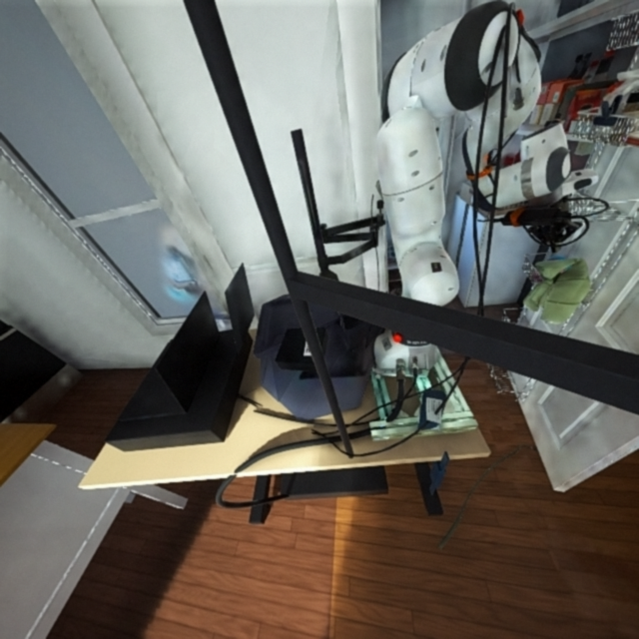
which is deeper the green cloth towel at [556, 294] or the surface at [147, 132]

The surface at [147, 132].

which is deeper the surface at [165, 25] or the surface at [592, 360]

The surface at [165, 25].

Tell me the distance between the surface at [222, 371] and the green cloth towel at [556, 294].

Roughly 123.7 cm.

